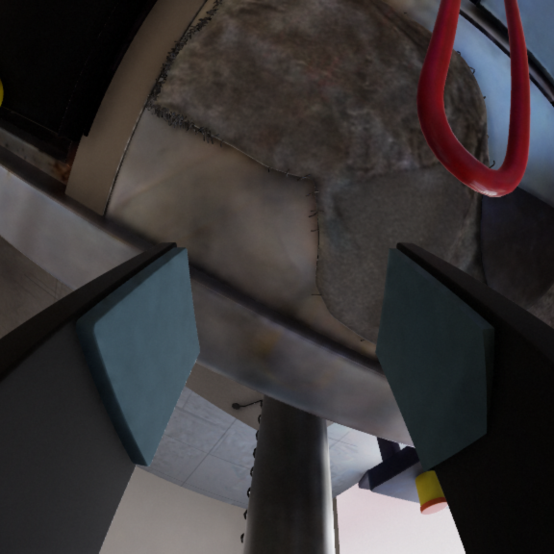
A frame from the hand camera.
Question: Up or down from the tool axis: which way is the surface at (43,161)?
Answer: up

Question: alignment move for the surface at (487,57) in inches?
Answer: right 6.1 inches, up 5.6 inches

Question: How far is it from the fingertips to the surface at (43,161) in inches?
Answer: 11.9 inches

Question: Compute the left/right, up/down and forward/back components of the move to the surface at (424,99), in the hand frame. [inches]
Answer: right 1.3 inches, up 2.0 inches, forward 0.2 inches

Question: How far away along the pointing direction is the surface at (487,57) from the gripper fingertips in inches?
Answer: 5.4 inches

